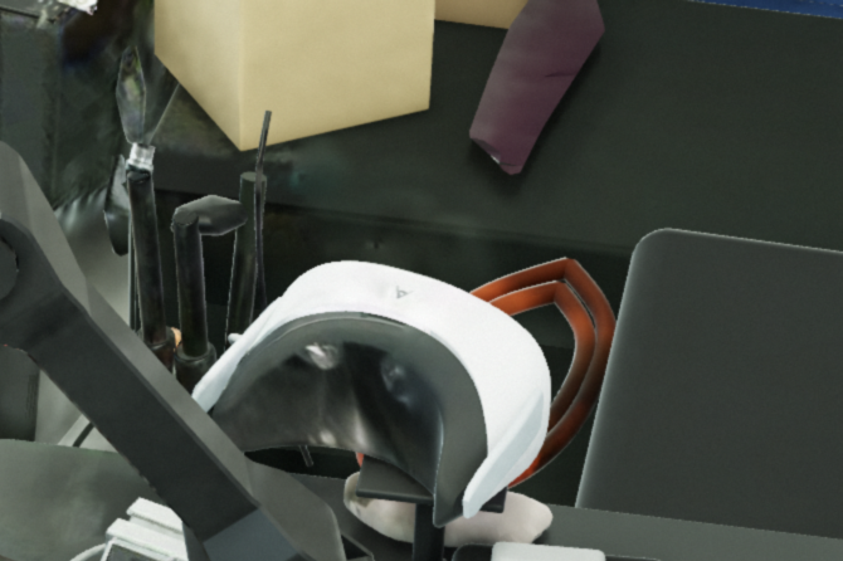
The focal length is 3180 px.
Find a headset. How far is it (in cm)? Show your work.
Pixel: (412, 356)
Opposite edges: (246, 329), (542, 444)
Size in the image = √((542 − 246)² + (444 − 329)²) = 318 px
Real size ≈ 18.4 cm
Distance from the camera = focal length × real size / size in the image = 3180 × 18.4 / 318 = 184.0 cm
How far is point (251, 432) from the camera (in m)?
1.819
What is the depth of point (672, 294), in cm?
252.0
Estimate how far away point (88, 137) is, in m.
2.903
